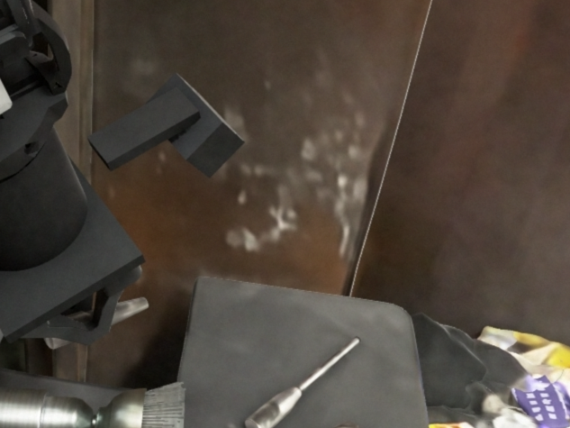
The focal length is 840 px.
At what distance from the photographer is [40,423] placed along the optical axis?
1.491ft

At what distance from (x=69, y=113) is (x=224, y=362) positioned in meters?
0.209

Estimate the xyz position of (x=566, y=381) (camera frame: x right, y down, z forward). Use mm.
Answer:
(258, 154, 770)

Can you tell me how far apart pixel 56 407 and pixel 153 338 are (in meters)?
0.284

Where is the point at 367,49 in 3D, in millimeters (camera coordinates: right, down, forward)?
(56, -111, 570)

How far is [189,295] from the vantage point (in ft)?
2.331

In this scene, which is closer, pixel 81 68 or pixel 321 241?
pixel 81 68

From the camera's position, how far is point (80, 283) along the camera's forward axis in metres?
0.345

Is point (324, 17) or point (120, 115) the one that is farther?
point (120, 115)

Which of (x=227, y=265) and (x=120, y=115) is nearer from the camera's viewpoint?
(x=120, y=115)

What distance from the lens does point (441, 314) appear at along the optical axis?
2.797ft

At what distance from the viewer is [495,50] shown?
0.692 meters

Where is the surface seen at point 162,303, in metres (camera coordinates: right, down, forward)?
(-0.106, 0.077, 0.719)

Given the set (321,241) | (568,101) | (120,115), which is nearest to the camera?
(120,115)

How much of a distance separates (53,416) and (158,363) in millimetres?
307

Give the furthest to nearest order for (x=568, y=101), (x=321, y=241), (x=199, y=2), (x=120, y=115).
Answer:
(x=568, y=101), (x=321, y=241), (x=120, y=115), (x=199, y=2)

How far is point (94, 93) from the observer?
23.70 inches

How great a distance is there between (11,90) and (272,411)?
0.289m

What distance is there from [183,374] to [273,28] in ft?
0.792

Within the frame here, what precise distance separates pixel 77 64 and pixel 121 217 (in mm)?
132

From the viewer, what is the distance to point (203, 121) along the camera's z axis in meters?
0.381

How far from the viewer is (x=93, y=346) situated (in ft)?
2.446

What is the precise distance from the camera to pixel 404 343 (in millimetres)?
622
